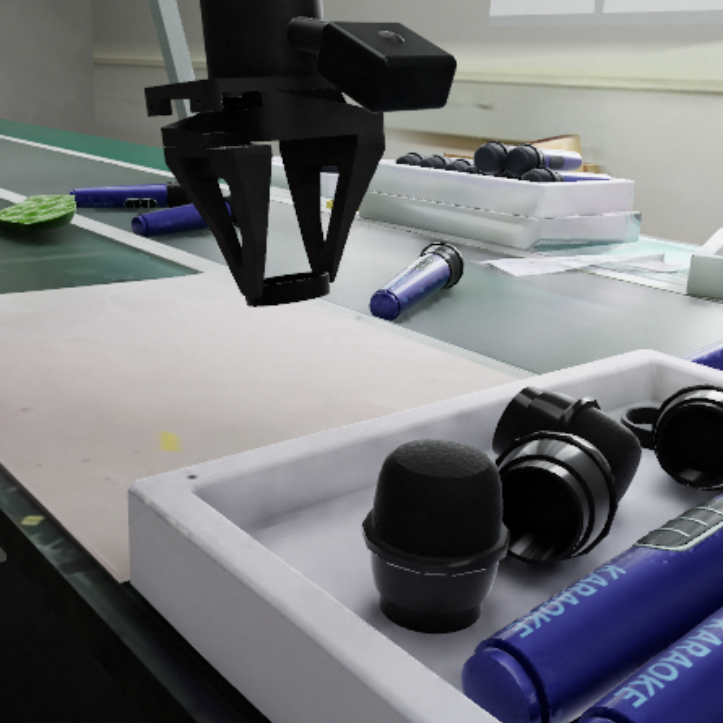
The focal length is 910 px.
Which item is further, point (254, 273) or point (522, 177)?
point (522, 177)

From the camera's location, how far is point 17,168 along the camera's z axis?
1.967 m

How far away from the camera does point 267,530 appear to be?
1.241 ft

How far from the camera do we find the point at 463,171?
4.509ft

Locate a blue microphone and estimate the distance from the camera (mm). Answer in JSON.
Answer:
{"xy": [431, 262], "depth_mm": 923}

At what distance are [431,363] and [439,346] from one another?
0.183 ft

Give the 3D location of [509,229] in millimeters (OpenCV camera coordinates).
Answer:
(208, -185, 1268)

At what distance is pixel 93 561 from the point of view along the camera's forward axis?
15.51 inches

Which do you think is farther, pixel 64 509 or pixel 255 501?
pixel 64 509

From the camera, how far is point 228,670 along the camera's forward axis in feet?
1.017

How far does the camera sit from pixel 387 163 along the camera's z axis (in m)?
1.428

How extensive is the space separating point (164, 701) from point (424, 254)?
693 millimetres

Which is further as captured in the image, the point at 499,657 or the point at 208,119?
the point at 208,119

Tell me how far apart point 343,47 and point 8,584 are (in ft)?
5.392

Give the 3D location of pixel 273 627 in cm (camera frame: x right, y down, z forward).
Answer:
(-2.7, 8.1, 28.2)

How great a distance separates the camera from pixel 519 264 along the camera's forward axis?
1130 mm

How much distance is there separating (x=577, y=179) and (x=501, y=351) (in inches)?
25.78

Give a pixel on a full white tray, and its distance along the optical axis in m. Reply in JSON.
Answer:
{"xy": [548, 176], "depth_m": 1.279}

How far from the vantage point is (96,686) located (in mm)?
1482
